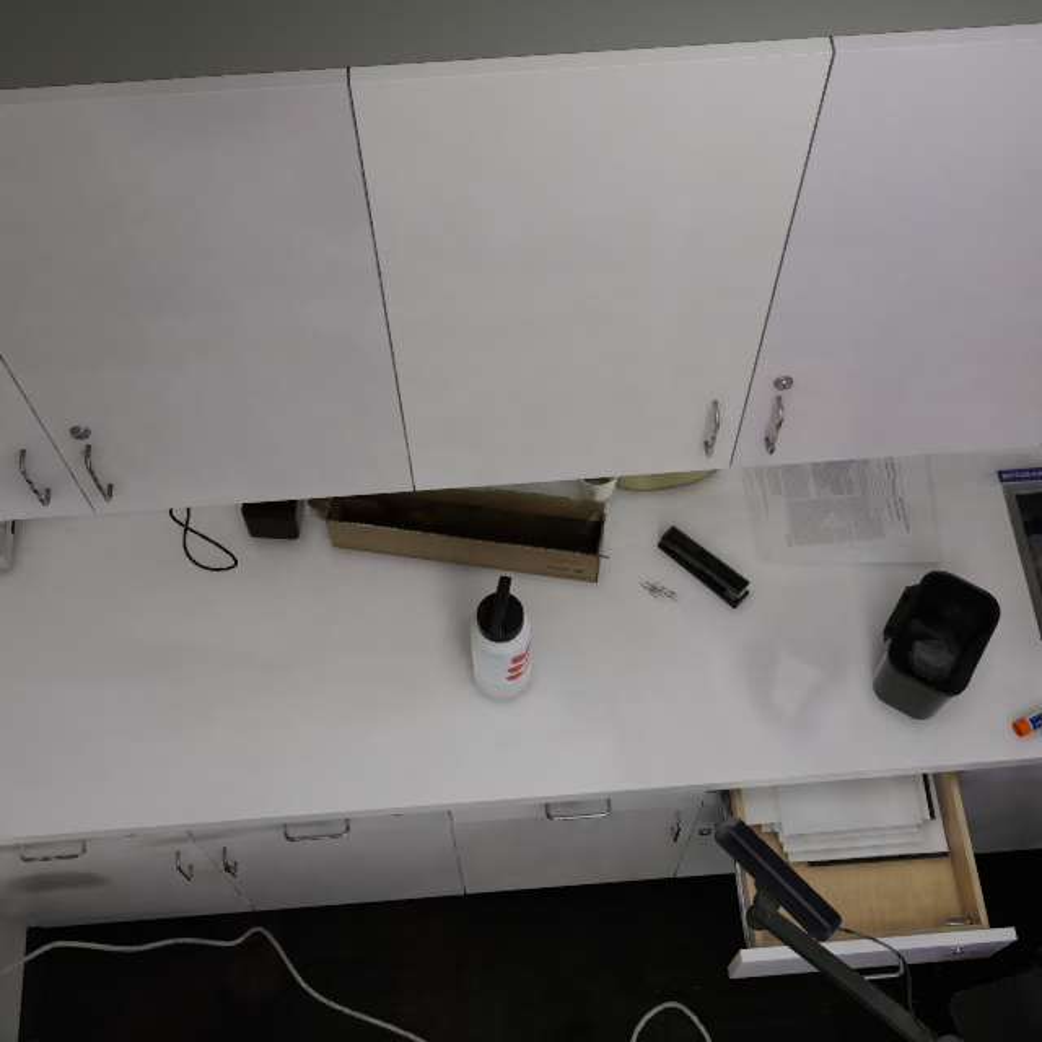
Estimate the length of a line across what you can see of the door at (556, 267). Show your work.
Actual span ≈ 42.9 cm
Opposite edges: (381, 279), (783, 253)
Apparent span = sqrt((783 - 381)^2 + (279 - 253)^2) = 403 px
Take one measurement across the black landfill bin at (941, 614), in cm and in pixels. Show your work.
Actual span ≈ 23.0 cm
Opposite edges: (898, 711), (964, 579)
Apparent span = sqrt((964 - 898)^2 + (711 - 579)^2) = 148 px
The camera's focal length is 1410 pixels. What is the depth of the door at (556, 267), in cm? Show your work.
Depth = focal length * actual span / apparent span = 1410 * 42.9 / 403 = 150.1 cm
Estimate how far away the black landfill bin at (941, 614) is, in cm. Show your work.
Depth = focal length * actual span / apparent span = 1410 * 23.0 / 148 = 219.1 cm
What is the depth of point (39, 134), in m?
1.266
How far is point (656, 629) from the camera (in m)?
2.317
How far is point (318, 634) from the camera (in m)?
2.319
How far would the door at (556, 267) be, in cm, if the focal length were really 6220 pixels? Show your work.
Depth = focal length * actual span / apparent span = 6220 * 42.9 / 403 = 662.1 cm
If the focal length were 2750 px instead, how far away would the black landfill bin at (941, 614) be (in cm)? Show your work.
Depth = focal length * actual span / apparent span = 2750 * 23.0 / 148 = 427.4 cm
